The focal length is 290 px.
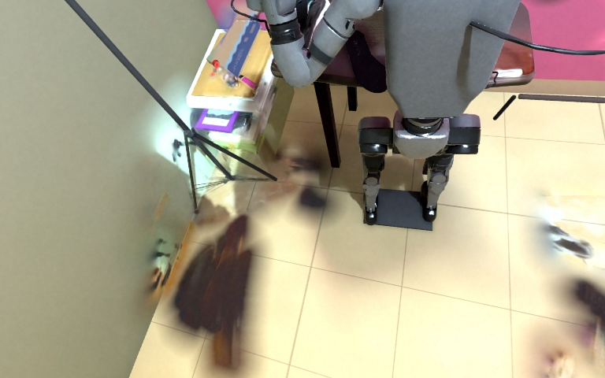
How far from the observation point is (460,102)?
595 mm

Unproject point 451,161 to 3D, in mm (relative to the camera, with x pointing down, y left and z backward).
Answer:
(-101, -540, -1054)

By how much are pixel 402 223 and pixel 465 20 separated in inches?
40.00

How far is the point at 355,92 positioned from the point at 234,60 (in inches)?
25.30

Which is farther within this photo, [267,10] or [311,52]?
[311,52]

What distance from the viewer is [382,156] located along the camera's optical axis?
1.093m

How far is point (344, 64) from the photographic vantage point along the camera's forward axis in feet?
2.882

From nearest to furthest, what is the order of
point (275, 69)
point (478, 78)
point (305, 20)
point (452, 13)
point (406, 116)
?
1. point (452, 13)
2. point (478, 78)
3. point (406, 116)
4. point (305, 20)
5. point (275, 69)

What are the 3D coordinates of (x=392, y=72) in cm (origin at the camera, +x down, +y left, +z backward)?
(-23.0, -17.7, -57.3)

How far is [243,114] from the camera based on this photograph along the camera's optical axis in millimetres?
1412

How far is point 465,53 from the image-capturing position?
1.666ft

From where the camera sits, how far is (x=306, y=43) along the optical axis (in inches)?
35.00

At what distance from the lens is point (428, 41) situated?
50.3cm

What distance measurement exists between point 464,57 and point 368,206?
88.5 cm

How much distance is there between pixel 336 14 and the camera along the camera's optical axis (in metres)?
0.532

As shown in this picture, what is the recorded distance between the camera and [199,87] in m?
1.405

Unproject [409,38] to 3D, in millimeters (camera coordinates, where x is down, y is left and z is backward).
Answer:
(-261, -186, -508)

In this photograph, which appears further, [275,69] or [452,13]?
[275,69]

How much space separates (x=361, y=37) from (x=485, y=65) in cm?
47.7

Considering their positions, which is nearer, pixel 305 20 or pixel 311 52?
pixel 311 52

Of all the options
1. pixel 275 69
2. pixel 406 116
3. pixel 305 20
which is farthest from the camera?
pixel 275 69

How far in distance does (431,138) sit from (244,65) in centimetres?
100.7

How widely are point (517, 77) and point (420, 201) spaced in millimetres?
729
